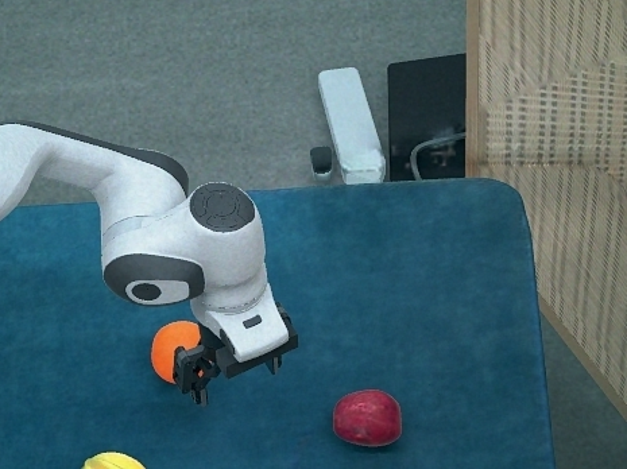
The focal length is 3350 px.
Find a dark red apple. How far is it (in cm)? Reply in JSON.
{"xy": [359, 422], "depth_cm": 403.1}
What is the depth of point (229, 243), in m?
3.615
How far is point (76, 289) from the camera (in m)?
4.264
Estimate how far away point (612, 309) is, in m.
4.788
